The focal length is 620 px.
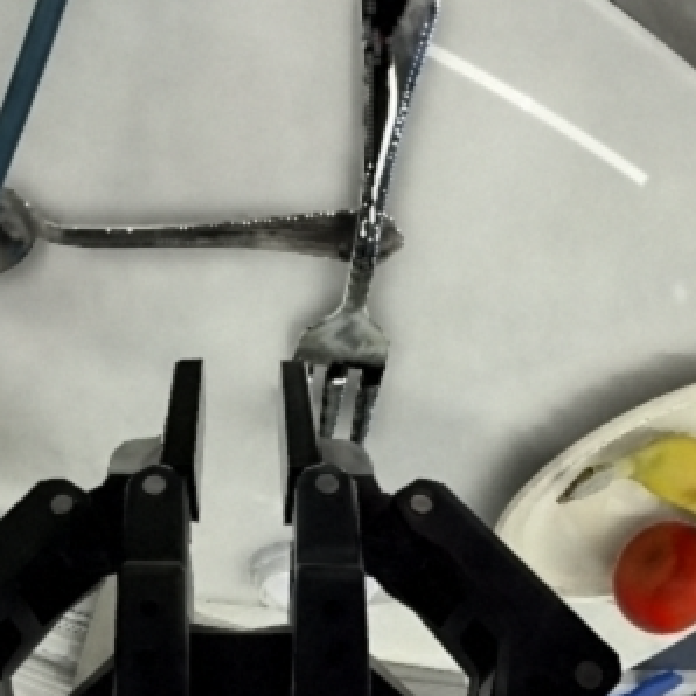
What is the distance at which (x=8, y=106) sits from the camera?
0.136m

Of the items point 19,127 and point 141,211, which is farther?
point 141,211

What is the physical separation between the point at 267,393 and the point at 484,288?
111 mm

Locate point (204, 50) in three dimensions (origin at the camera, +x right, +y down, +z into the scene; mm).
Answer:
(-45, -99, 184)

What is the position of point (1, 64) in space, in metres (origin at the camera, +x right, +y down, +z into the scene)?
(-0.122, -0.102, 0.179)

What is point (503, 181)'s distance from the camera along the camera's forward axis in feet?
0.725

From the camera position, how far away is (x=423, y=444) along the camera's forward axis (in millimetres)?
315

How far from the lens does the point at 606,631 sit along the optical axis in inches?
20.00

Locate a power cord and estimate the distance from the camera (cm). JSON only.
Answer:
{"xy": [3, 141], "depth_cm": 14.0}

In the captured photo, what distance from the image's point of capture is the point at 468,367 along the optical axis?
0.281 meters

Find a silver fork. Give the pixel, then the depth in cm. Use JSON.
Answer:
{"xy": [414, 12], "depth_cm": 17.5}

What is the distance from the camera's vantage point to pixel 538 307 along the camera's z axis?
260 mm

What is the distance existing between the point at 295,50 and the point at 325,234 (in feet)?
0.232

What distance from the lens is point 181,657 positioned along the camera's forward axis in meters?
0.085

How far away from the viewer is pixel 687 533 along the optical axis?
0.344 meters

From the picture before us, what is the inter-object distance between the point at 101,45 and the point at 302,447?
0.497 feet

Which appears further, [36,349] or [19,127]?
[36,349]

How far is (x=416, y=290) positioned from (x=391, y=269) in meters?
0.015
